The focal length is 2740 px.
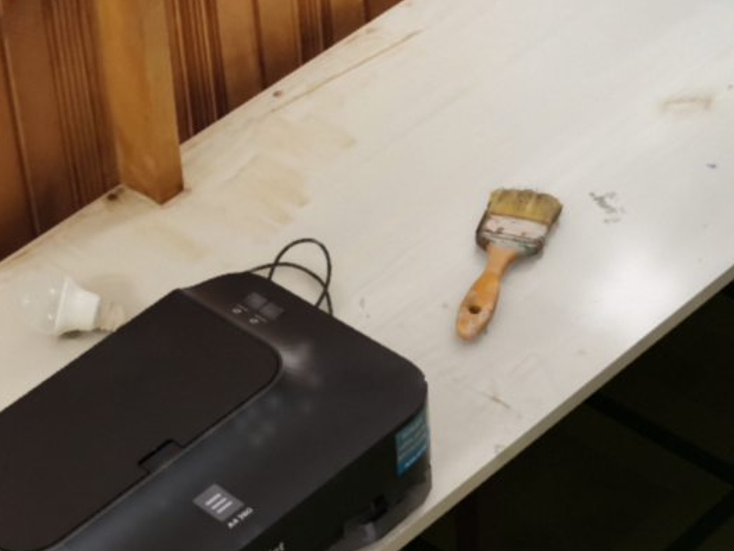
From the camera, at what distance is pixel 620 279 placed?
2439mm

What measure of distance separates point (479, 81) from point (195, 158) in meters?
0.294

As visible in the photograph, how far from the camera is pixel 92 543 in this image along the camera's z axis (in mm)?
2050

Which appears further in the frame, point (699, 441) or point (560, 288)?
point (699, 441)

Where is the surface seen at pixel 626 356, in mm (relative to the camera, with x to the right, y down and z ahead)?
(224, 70, 2369)

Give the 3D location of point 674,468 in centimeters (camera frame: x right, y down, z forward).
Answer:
(36.5, 22.8, 324.6)

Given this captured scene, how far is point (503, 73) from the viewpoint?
105.85 inches

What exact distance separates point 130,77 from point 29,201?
16.0 centimetres

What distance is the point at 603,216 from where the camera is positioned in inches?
98.77

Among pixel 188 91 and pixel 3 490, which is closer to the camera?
pixel 3 490

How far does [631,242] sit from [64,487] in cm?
64.1

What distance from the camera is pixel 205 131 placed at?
103.89 inches

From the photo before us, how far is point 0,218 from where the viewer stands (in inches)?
99.10

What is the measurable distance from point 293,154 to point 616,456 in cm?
82.6

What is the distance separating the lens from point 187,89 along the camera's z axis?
264.7 cm

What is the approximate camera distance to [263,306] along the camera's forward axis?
226.1 centimetres

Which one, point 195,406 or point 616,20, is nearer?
point 195,406
